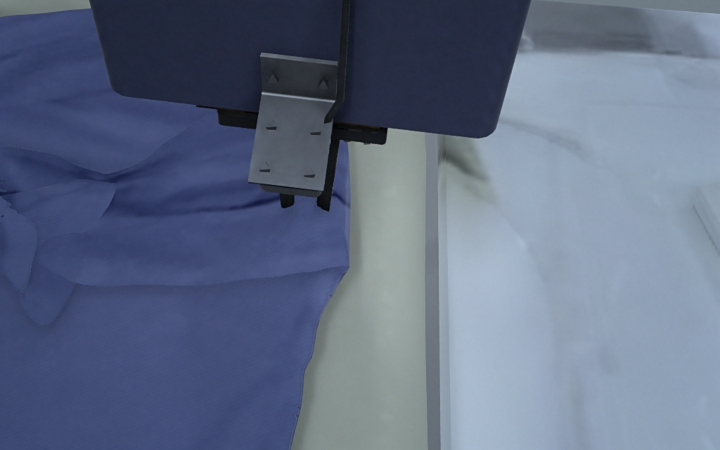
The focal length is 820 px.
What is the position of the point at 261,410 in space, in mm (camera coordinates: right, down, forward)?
(-41, 77, 341)

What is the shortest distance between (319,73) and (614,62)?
0.512 m

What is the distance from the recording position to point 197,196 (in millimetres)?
406

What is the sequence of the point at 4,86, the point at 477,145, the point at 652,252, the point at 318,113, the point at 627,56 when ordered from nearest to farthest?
the point at 318,113 → the point at 4,86 → the point at 652,252 → the point at 477,145 → the point at 627,56

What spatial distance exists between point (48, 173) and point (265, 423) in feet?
0.594

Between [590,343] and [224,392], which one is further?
[590,343]

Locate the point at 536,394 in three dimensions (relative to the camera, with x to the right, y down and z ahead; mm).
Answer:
(114, 110, 532)

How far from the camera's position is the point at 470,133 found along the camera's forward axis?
30.9 cm

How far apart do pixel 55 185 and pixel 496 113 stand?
0.233m

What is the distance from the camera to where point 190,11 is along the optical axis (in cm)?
27.7

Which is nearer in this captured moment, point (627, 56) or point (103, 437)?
point (103, 437)

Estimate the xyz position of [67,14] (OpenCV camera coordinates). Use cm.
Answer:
(-17.8, -12.8, 50.0)

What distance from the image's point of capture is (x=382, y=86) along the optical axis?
11.60 inches

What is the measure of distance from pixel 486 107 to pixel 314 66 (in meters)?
0.064

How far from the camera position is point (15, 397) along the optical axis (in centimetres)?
35.0

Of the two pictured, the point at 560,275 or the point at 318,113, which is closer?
the point at 318,113

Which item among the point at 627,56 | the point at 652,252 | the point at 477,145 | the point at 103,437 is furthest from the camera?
the point at 627,56

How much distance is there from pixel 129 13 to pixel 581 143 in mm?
468

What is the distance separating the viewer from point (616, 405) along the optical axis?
53.1 cm

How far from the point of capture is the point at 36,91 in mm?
458

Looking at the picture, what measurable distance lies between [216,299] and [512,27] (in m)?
0.184

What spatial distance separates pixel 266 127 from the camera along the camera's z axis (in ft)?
0.969

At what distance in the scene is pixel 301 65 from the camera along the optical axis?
288mm
